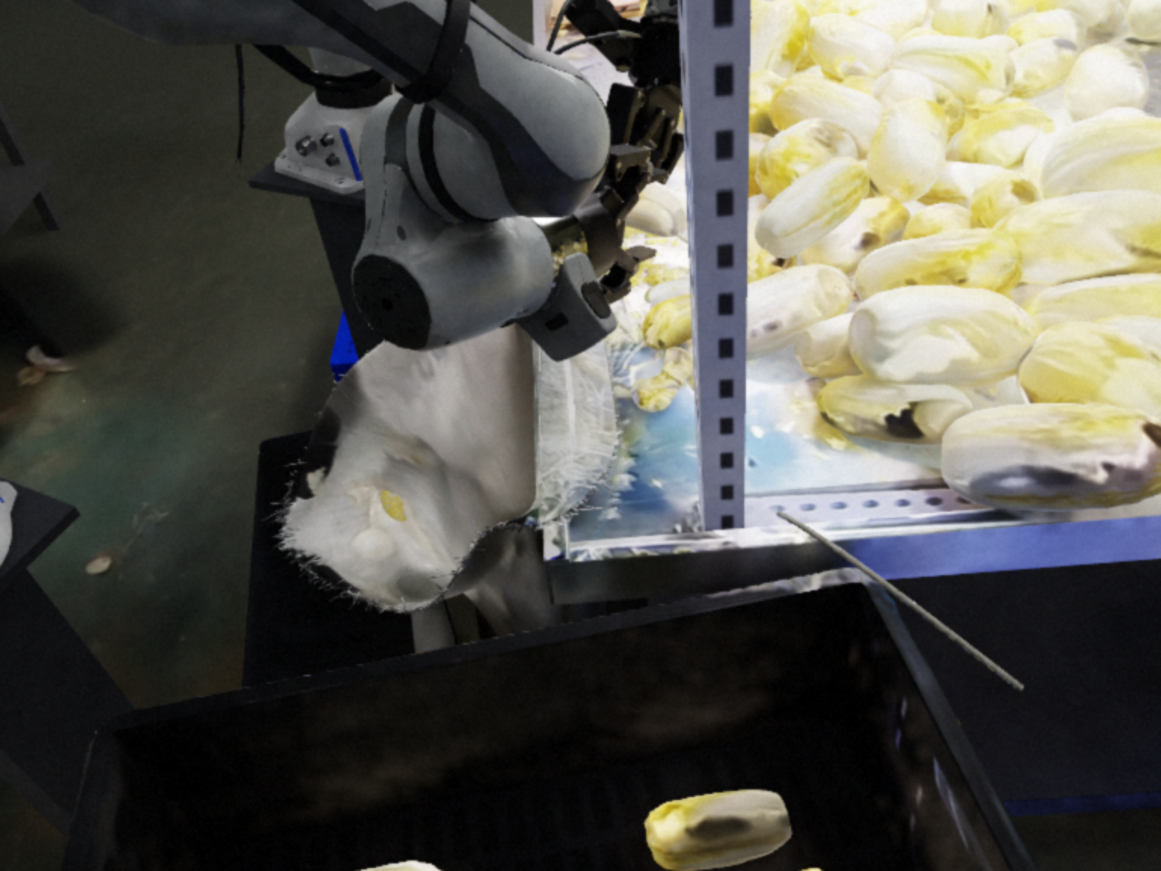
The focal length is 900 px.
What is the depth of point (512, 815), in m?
0.781
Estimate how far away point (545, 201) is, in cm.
55.2
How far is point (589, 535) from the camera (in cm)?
74.6
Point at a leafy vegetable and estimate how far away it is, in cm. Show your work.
Location: (1063, 245)
Endpoints: (1087, 191), (1098, 277)
Size in pixels = sqrt((1098 - 1087)^2 + (277 - 191)^2) = 87 px
Physical size: about 8.0 cm
Depth = focal length * physical size / size in pixels = 900 * 8.0 / 87 = 82.8 cm
